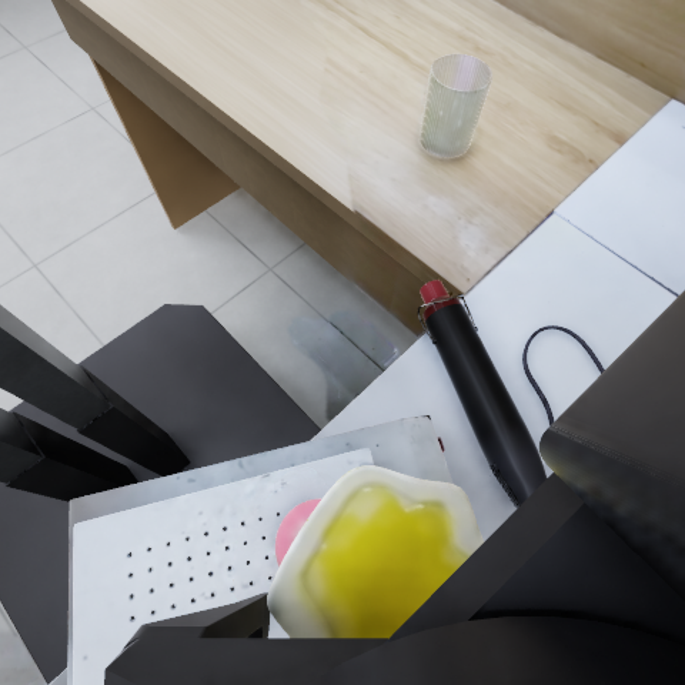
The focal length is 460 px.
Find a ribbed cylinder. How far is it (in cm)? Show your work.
Location: (460, 80)
Edges: (425, 101), (482, 110)
Size in pixels = sqrt((482 - 425)^2 + (110 - 101)^2) = 58 px
Actual size: about 6.7 cm
Distance from the camera = focal length * actual size / size in pixels = 460 * 6.7 / 58 = 53.1 cm
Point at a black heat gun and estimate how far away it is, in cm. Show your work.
Location: (458, 361)
Edges: (459, 401), (502, 380)
Size in pixels = sqrt((502 - 459)^2 + (401 - 380)^2) = 48 px
Actual size: about 4.2 cm
Distance from the camera = focal length * actual size / size in pixels = 460 * 4.2 / 48 = 40.2 cm
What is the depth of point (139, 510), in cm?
25.0
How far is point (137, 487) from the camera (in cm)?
31.1
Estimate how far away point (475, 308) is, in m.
0.487
